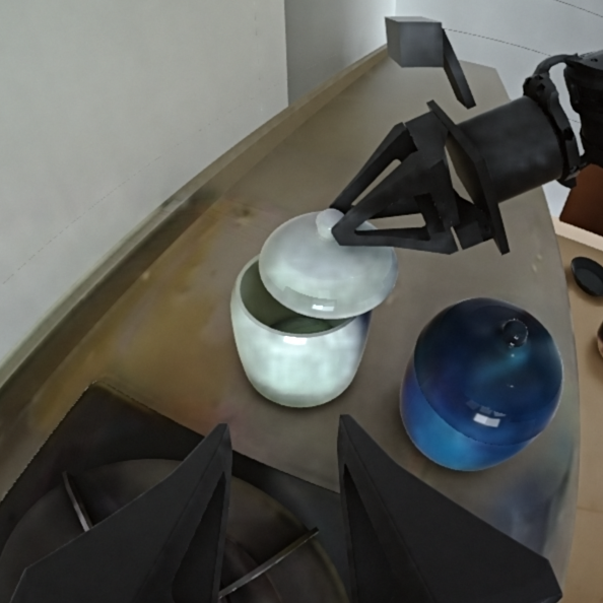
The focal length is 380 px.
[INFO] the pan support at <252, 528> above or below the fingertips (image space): below
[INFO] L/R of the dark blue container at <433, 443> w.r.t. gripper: right
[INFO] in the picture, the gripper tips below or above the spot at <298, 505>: above
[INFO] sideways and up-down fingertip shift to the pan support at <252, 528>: left by 1.7 centimetres, down by 14.6 centimetres
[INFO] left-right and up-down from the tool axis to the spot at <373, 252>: right by 6.2 centimetres, up by 0.6 centimetres
